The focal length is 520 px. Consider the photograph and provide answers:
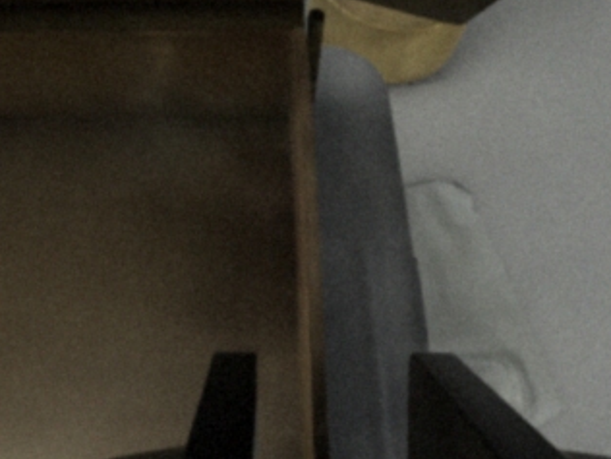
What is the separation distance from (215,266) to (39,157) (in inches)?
2.50

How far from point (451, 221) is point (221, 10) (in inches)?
7.73

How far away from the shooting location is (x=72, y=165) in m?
0.15

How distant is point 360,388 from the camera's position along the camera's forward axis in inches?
5.16

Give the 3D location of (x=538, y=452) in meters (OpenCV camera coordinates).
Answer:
(0.023, 0.022, 0.055)

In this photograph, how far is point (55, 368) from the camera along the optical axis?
0.423 feet

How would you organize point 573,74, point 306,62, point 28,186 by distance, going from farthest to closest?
point 573,74
point 28,186
point 306,62

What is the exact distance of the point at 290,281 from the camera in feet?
0.47

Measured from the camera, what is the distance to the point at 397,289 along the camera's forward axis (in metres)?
0.14

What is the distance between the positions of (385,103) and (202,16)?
0.219 feet

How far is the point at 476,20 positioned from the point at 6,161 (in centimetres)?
29.8

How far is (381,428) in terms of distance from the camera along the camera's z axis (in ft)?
0.42

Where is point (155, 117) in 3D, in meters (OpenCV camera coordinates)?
(-0.047, -0.035, 0.157)

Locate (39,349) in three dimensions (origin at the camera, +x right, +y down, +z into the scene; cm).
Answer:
(-6.8, 3.0, 13.0)

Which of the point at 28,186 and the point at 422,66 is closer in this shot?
the point at 28,186

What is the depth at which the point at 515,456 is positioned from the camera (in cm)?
5.4

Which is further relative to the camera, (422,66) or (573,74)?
(573,74)

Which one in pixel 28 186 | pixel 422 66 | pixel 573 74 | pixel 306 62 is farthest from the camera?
pixel 573 74

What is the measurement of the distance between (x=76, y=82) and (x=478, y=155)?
9.00 inches

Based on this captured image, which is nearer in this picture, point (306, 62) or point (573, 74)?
point (306, 62)

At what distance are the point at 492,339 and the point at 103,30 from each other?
0.726 ft

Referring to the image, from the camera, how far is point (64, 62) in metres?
0.13

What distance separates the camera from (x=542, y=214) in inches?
11.44
